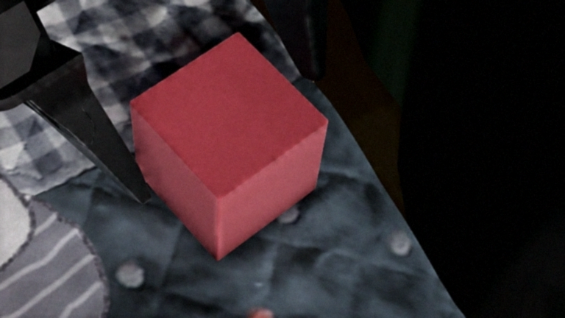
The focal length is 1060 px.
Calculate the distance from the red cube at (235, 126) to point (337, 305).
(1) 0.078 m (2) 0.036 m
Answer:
(1) 0.078 m
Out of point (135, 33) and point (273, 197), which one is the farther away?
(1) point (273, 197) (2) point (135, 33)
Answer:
(2) point (135, 33)
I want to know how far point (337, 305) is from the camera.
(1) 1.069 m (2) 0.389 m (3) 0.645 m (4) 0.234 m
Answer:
(2) 0.389 m
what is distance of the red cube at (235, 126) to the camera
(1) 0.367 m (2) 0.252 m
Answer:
(1) 0.367 m
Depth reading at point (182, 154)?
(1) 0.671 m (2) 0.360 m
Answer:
(2) 0.360 m
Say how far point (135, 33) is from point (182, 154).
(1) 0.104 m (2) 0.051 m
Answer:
(1) 0.104 m
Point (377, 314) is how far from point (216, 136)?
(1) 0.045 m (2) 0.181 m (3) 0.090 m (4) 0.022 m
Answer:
(3) 0.090 m
